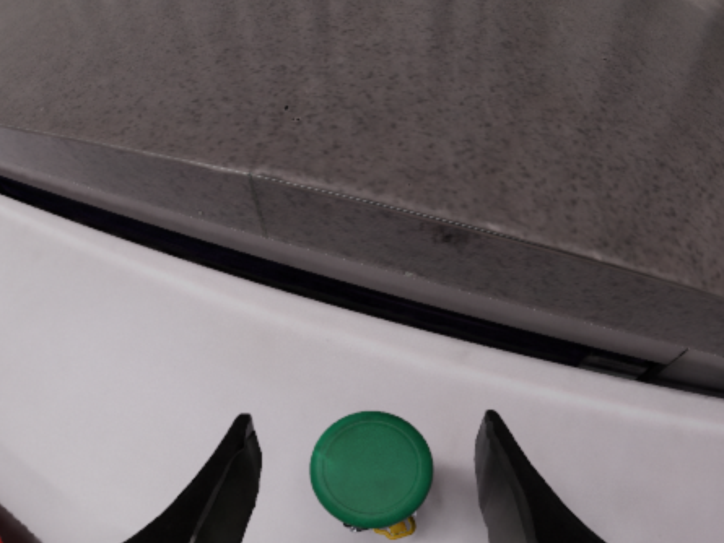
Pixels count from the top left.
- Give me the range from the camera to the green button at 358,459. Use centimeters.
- 12.8 centimetres.
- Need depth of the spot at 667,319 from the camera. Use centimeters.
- 15.3 centimetres.
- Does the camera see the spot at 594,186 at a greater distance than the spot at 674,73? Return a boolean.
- False
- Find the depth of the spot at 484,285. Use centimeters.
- 17.6 centimetres.
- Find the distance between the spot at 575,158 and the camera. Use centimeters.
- 17.3 centimetres.
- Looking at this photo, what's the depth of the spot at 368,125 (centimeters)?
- 18.4 centimetres.
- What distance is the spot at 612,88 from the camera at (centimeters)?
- 20.8 centimetres.
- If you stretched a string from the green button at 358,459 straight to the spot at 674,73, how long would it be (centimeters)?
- 29.2 centimetres.
